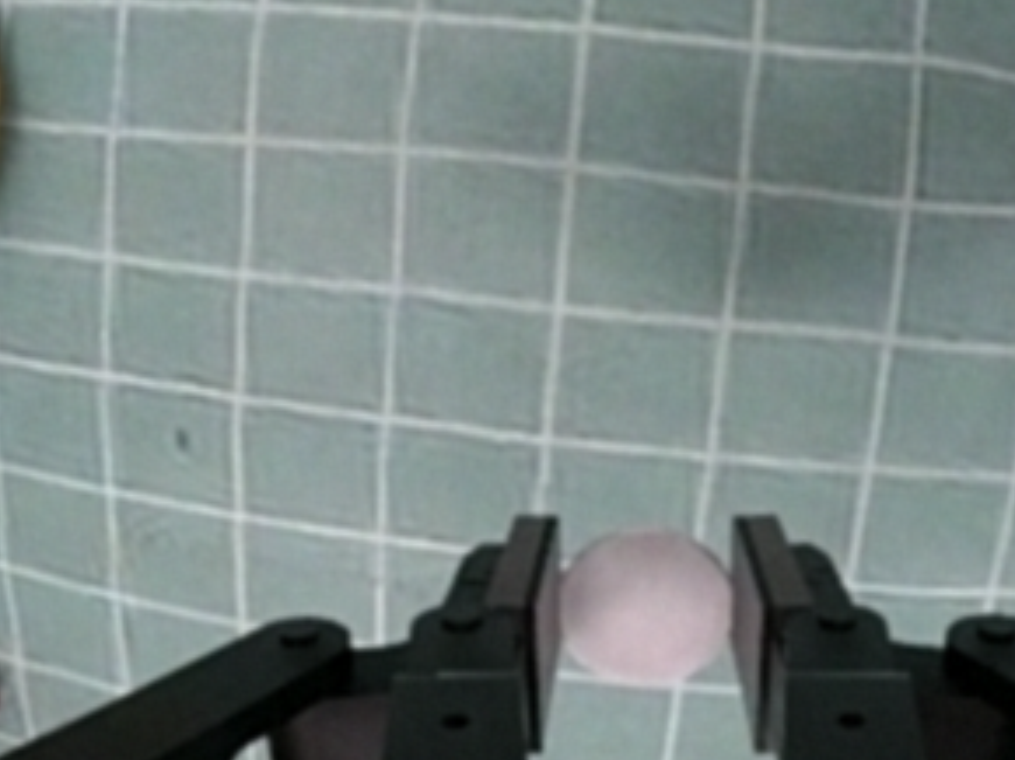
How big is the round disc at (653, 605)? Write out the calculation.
Physical span ≈ 2.7 cm
Edges: (560, 605), (730, 605)
Span in pixels = 730 − 560 = 170 px
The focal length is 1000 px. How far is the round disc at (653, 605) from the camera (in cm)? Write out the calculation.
Distance = focal length × physical span / span in pixels = 1000 × 2.7 / 170 = 15.9 cm
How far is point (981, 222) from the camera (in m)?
0.28
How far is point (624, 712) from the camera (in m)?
0.30
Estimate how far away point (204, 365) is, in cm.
28.6
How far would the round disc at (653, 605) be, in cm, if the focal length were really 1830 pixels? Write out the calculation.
Distance = focal length × physical span / span in pixels = 1830 × 2.7 / 170 = 29.1 cm
